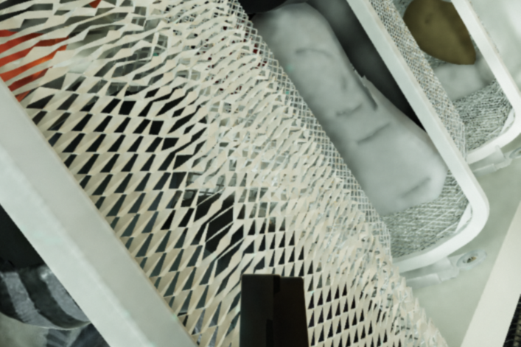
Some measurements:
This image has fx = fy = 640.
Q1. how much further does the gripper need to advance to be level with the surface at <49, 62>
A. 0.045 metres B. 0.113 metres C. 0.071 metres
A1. A

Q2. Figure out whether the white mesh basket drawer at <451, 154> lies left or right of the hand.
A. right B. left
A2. A

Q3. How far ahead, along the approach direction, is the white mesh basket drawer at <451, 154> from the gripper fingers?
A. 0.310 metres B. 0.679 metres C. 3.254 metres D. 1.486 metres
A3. A

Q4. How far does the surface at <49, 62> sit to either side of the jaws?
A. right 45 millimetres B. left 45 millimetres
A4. B

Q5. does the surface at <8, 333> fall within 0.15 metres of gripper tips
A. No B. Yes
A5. A

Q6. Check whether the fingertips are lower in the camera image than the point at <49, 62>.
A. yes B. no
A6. A

